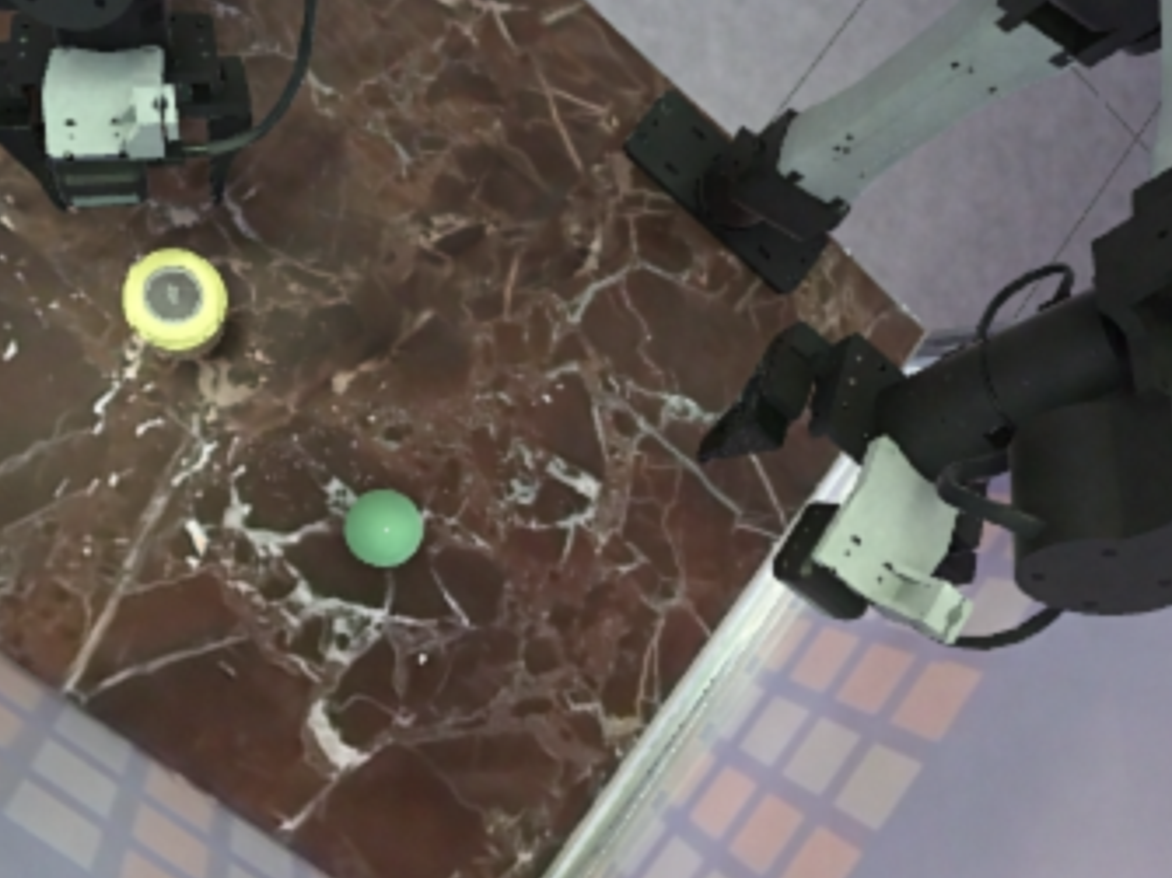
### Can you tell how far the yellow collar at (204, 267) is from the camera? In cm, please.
Roughly 62.0 cm.

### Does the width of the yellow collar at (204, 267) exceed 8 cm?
Nope.

